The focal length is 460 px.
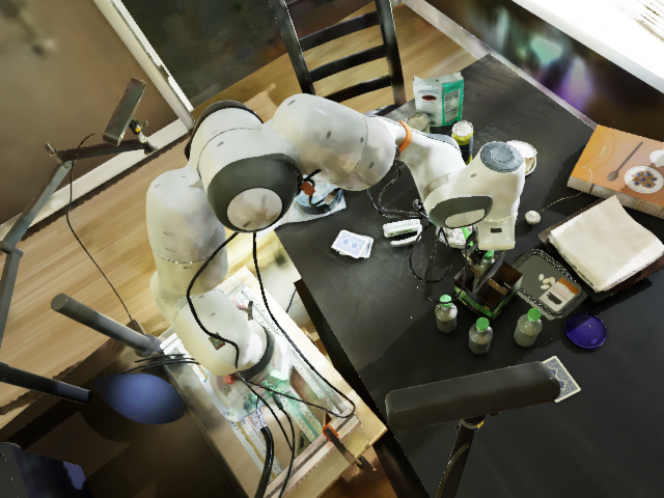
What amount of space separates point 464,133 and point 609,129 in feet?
1.312

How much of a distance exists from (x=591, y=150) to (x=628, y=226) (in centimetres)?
26.3

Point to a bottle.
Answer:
[478, 338]

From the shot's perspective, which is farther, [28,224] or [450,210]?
[28,224]

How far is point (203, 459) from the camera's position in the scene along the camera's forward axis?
1.057 meters

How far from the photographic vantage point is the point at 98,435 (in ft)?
3.755

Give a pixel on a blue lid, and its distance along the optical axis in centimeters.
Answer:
[584, 329], 106.9 centimeters

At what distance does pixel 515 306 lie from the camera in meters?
1.138

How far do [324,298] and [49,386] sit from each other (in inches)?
27.44

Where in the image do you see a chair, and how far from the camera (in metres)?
(281, 17), 1.598 metres

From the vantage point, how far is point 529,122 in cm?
139.3

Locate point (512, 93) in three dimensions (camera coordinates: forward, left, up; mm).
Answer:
(1462, -577, 497)

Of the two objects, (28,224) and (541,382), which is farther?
(28,224)

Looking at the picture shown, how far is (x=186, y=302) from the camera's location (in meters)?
0.783

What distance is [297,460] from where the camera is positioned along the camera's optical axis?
1.003 metres

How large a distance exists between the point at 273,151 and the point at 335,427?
68.9 centimetres

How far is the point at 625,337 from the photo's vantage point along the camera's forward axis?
104.8 centimetres

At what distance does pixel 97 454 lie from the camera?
44.12 inches

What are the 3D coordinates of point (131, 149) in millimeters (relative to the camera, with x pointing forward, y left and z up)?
(1097, 483, 238)

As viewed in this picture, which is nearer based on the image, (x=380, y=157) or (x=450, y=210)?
(x=380, y=157)
